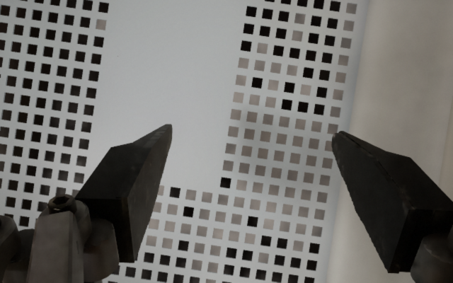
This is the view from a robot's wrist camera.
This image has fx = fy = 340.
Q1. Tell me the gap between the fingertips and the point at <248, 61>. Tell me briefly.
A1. It's 85 mm.

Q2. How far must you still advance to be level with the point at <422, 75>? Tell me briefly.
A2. Around 29 mm forward.

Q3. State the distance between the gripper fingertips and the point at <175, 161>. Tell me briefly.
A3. The point at <175, 161> is 85 mm away.

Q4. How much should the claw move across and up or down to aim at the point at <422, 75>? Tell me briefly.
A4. Shift 80 mm right and 17 mm up.

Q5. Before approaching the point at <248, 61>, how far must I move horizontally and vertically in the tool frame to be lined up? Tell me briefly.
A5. The gripper should go 1 mm right and 11 mm up.

